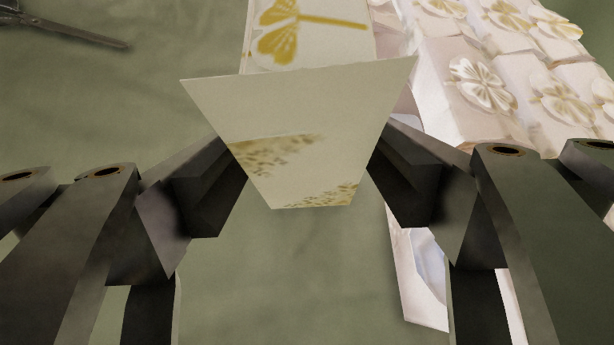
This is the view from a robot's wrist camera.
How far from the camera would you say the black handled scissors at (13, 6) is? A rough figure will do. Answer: 8 in
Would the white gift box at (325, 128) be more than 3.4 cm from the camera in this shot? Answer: yes
